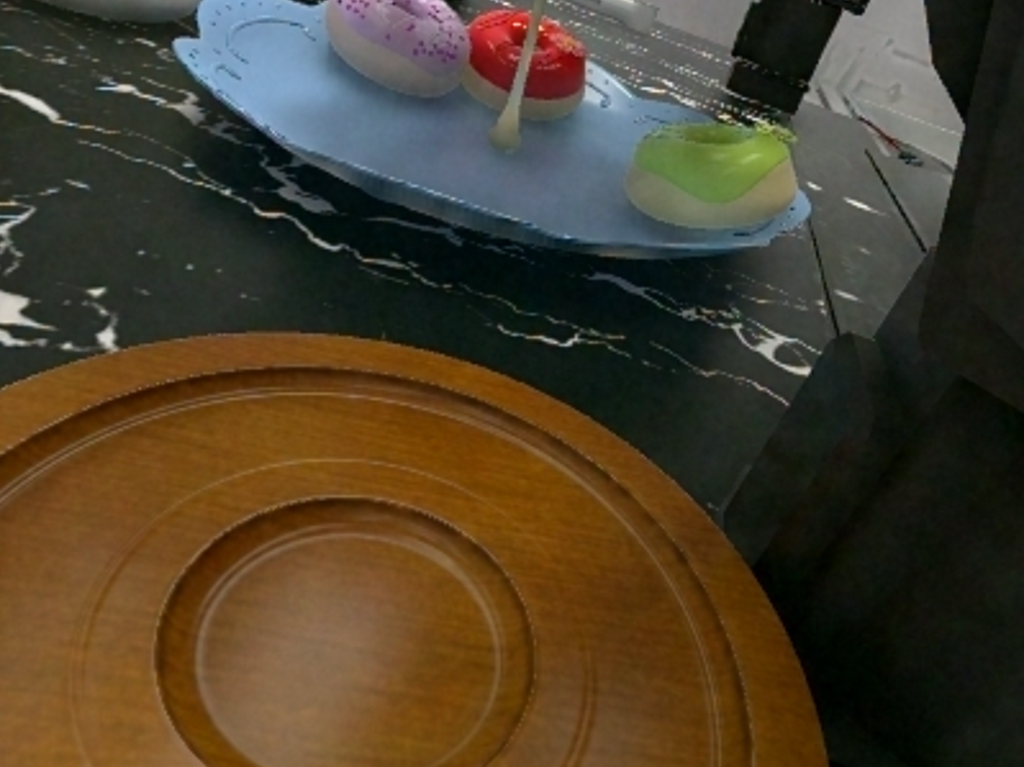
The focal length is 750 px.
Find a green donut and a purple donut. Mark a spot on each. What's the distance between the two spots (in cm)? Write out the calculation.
Green donut: pixel (683, 162), depth ≈ 28.5 cm
Purple donut: pixel (399, 26), depth ≈ 32.6 cm
Gap across the image ≈ 13.7 cm
Depth gap = 32.6 - 28.5 = 4.1 cm
Distance = √(gap across the image² + depth gap²) = √(13.7² + 4.1²) = 14.3 cm
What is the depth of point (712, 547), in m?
0.106
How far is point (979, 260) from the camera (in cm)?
6.7
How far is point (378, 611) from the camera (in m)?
0.089
